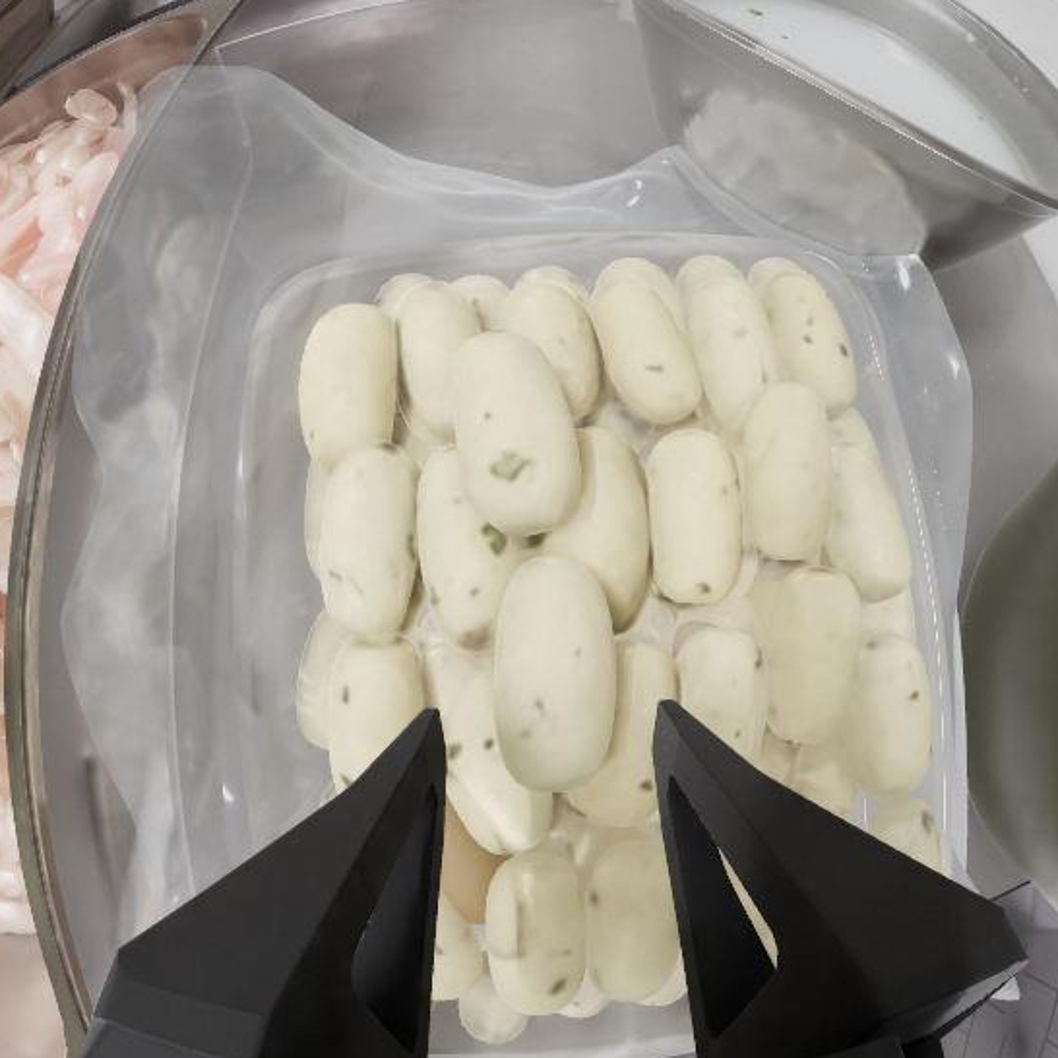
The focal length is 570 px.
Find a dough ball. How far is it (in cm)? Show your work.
Position in the image: (555, 607)
Endpoints: (555, 556), (555, 792)
Size in pixels = 792 - 556 = 236 px
Physical size ~ 5.6 cm
Distance from the camera = focal length * physical size / size in pixels = 570 * 5.6 / 236 = 13.5 cm
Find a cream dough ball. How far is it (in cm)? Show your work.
Position in the image: (504, 446)
Endpoints: (457, 446), (571, 418)
Size in pixels = sqrt((571 - 457)**2 + (446 - 418)**2) = 117 px
Physical size ~ 3.0 cm
Distance from the camera = focal length * physical size / size in pixels = 570 * 3.0 / 117 = 14.6 cm
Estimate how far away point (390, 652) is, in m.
0.159
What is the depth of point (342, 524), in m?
0.159
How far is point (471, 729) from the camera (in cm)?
15.3
